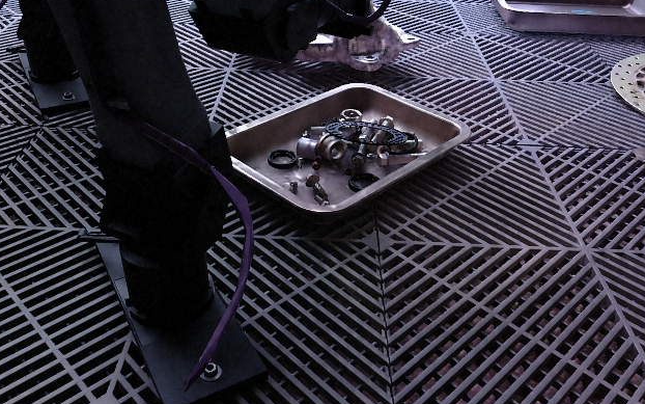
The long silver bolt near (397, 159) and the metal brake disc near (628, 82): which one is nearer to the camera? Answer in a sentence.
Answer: Out of the long silver bolt near (397, 159) and the metal brake disc near (628, 82), closest to the camera is the long silver bolt.
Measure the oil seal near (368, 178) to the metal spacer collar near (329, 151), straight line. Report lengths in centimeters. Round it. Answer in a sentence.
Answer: From the oil seal near (368, 178) to the metal spacer collar near (329, 151) it is 5 centimetres.
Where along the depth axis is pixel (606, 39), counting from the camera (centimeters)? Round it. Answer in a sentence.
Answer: The camera sees pixel (606, 39) at a depth of 107 centimetres.
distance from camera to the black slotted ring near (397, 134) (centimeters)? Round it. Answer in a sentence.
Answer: Seen from the camera, the black slotted ring near (397, 134) lies at a depth of 70 centimetres.
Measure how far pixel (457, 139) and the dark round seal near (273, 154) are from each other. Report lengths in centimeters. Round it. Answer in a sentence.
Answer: The Euclidean distance from pixel (457, 139) to the dark round seal near (273, 154) measures 21 centimetres.
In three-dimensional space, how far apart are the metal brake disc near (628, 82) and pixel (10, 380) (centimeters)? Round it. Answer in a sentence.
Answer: Taking depth into account, the metal brake disc near (628, 82) and pixel (10, 380) are 85 centimetres apart.
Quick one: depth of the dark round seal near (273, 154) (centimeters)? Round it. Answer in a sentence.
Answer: The z-distance from the camera to the dark round seal near (273, 154) is 69 centimetres.
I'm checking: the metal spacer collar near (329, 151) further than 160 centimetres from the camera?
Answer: no
